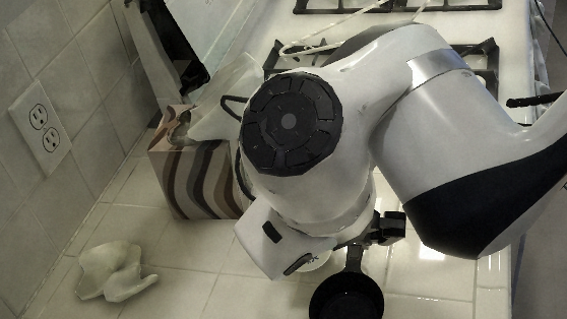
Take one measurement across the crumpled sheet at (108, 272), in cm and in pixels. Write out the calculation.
True size ≈ 9.5 cm
Edge pixels: (75, 291), (140, 256)
Size in the image = √((140 − 75)² + (291 − 256)²) = 74 px
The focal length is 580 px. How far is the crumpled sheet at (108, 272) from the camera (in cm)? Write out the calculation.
Depth = focal length × true size / size in the image = 580 × 9.5 / 74 = 74.5 cm
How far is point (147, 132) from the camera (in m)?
1.03
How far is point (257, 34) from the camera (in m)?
1.26
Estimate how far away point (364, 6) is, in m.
1.33
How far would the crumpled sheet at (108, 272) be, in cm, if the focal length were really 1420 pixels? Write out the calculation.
Depth = focal length × true size / size in the image = 1420 × 9.5 / 74 = 182.3 cm
